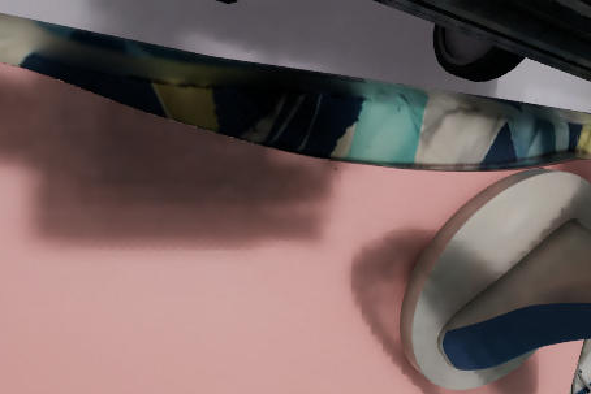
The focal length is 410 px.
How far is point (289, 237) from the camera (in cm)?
29.1
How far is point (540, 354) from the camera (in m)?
0.437
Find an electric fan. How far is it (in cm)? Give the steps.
Pixel: (527, 249)
Endpoints: (507, 176), (541, 347)
Size in the image = √((541 - 507)² + (347 - 176)²) = 174 px
True size ≈ 13.9 cm
Distance from the camera = focal length · true size / size in the image = 410 · 13.9 / 174 = 32.8 cm
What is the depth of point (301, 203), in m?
0.288
